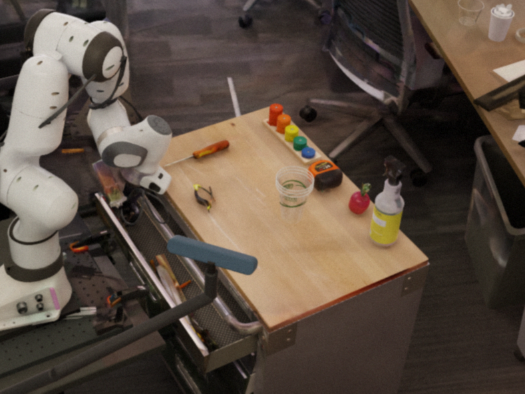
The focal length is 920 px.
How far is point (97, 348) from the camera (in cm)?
169.0
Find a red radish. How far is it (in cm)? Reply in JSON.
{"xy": [360, 197], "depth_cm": 230.6}
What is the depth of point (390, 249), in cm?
224.6
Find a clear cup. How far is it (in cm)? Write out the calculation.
Position in the image: (302, 181)
Edges: (276, 180), (314, 180)
Apparent size = 314 - 276 = 38 px
Real size ≈ 9.2 cm
Distance from the camera = focal length · real size / apparent size = 920 · 9.2 / 38 = 222.7 cm
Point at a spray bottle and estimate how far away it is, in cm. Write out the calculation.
Position in the image: (386, 202)
Edges: (373, 209), (401, 215)
Apparent size = √((401 - 373)² + (215 - 209)²) = 29 px
Real size ≈ 6.8 cm
Distance from the camera = focal length · real size / apparent size = 920 · 6.8 / 29 = 215.7 cm
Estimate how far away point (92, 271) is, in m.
2.281
